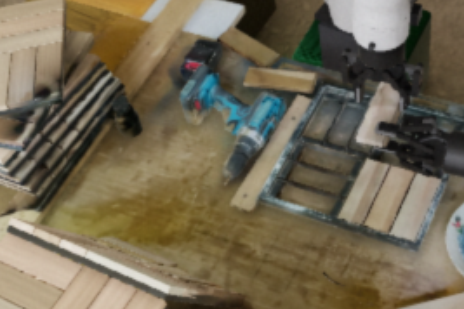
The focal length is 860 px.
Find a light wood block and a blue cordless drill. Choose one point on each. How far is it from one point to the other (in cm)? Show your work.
Light wood block: pixel (377, 110), depth: about 147.7 cm
Blue cordless drill: pixel (251, 138), depth: about 163.6 cm
Offset across the image: about 23.0 cm
Depth offset = 163.6 - 147.7 = 15.9 cm
Total distance = sqrt(offset across the image^2 + depth offset^2) = sqrt(23.0^2 + 15.9^2) = 28.0 cm
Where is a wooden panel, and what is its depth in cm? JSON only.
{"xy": [28, 42], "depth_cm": 162.1}
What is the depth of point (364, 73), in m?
1.423
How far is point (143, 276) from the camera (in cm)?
121.7
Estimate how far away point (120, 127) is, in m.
1.703
